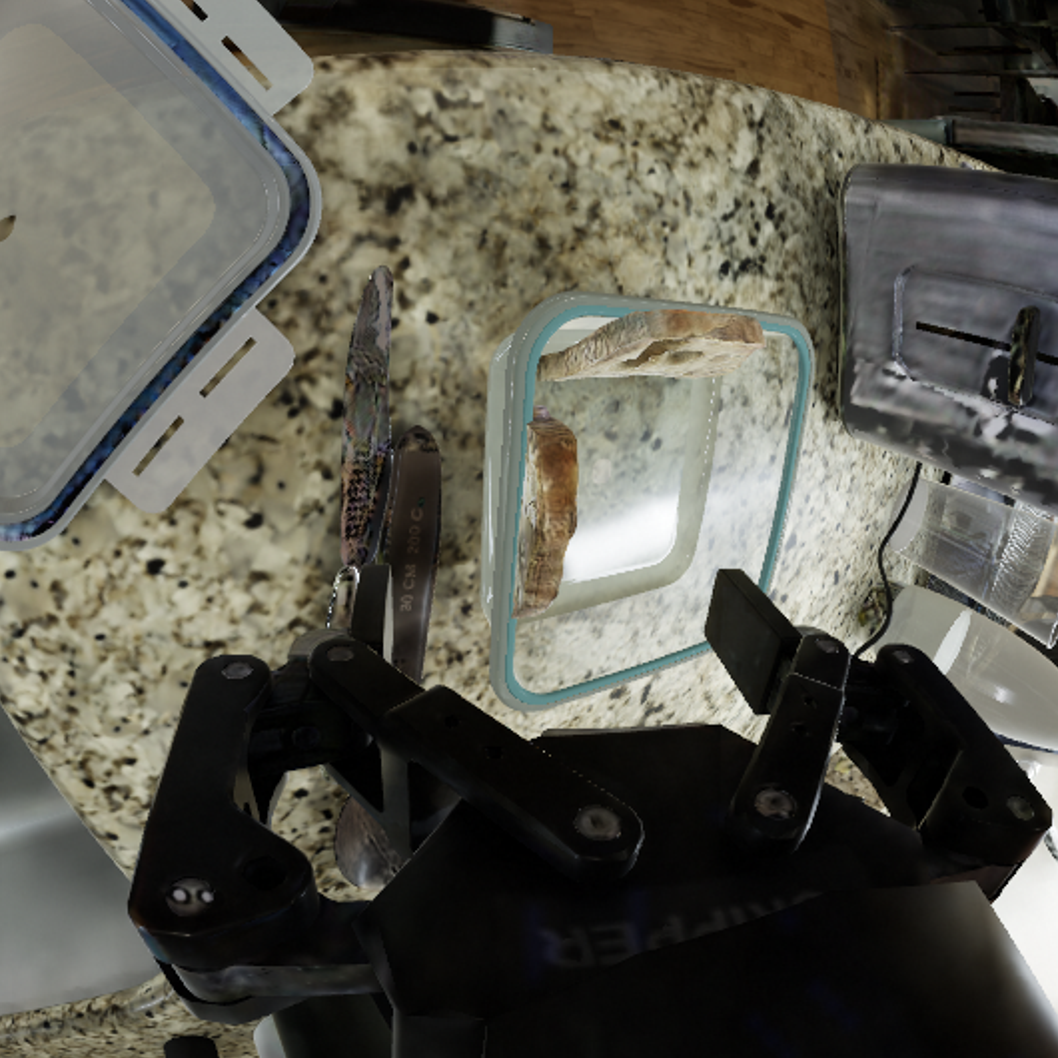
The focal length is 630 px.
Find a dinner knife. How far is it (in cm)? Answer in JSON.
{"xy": [362, 444], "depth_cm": 23.4}
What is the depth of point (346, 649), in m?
0.110
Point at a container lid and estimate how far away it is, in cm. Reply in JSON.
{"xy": [8, 376], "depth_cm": 16.5}
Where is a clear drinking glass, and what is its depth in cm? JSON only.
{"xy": [997, 541], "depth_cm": 36.8}
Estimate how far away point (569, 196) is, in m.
0.233
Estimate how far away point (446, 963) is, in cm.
5.8
